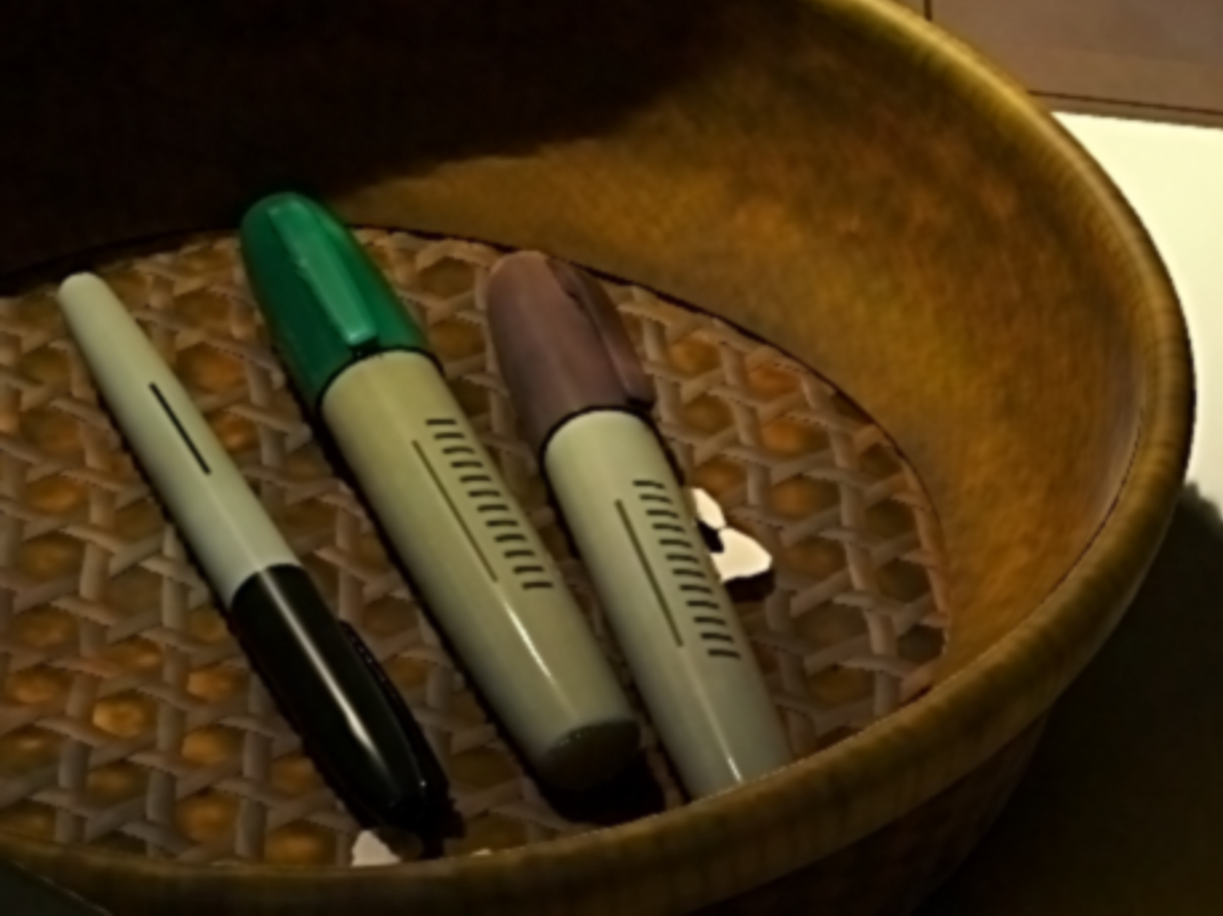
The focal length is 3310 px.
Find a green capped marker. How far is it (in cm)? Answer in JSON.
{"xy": [532, 642], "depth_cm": 47.4}
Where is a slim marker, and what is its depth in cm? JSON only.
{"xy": [145, 391], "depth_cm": 51.6}
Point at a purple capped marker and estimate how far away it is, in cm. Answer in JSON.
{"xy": [626, 487], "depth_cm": 49.6}
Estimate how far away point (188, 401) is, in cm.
51.7
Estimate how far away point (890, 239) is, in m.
0.568
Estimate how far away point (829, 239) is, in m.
0.574
